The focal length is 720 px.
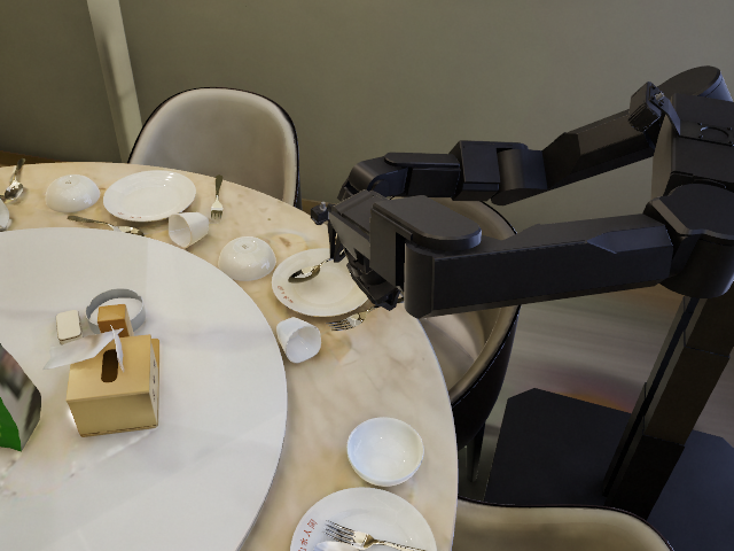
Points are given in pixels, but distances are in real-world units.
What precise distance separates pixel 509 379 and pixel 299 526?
138.3 centimetres

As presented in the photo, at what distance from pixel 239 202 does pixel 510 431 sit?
2.906 feet

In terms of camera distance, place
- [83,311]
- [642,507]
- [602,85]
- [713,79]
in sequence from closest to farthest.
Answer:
1. [713,79]
2. [83,311]
3. [642,507]
4. [602,85]

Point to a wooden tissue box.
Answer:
[135, 410]

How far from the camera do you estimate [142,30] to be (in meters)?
2.579

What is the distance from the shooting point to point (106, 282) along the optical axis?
4.565 feet

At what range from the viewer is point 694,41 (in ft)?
7.156

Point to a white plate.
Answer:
(162,188)

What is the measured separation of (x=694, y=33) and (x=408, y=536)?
1836 mm

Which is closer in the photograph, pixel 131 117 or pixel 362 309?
pixel 362 309

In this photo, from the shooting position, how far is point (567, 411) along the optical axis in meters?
1.885

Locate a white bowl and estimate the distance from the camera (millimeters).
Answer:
[85,193], 1610 millimeters

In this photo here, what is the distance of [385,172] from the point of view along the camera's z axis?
4.477ft

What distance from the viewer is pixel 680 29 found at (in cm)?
216.7

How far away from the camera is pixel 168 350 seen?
1263mm

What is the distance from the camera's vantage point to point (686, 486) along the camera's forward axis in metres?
1.724

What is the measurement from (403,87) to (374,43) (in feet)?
0.596

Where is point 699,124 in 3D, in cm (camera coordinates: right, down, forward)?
(50.3, -22.9, 109.0)

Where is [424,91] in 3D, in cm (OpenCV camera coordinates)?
(20.0, -63.5, 248.2)

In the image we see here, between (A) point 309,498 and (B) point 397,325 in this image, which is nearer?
(A) point 309,498
